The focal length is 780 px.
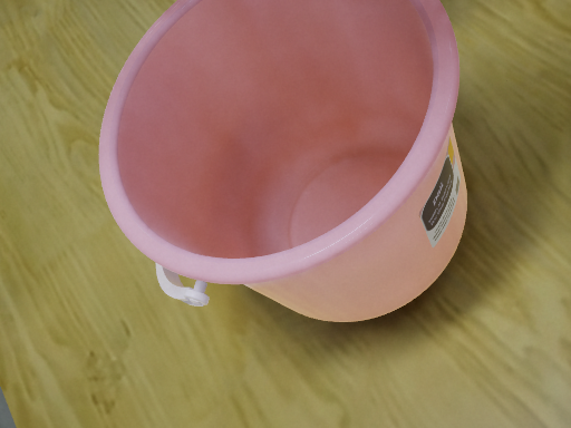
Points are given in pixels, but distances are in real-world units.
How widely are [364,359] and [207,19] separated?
0.802 ft

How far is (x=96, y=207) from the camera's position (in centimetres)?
67.4

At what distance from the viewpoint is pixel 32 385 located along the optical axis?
62.3 cm

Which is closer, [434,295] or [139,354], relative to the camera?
[434,295]

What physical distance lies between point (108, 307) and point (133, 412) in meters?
0.092

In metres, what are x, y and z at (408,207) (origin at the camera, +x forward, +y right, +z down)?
(0.401, 0.064, -0.003)

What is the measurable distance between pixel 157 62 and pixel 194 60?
0.028 meters

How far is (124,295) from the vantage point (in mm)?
623

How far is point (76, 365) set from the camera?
0.614m

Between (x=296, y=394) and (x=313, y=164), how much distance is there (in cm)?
17.4

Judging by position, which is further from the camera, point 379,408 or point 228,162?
point 228,162

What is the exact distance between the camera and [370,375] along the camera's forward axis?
0.517 meters

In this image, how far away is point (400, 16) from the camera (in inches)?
17.37

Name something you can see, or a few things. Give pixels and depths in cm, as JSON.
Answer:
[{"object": "pink plastic bucket", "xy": [329, 164], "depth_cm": 59.1}]

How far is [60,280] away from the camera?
25.83 inches

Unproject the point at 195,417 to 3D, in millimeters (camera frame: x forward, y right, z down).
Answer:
(555, -64, 145)

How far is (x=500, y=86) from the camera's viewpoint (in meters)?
0.567

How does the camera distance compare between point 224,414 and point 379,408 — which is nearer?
point 379,408
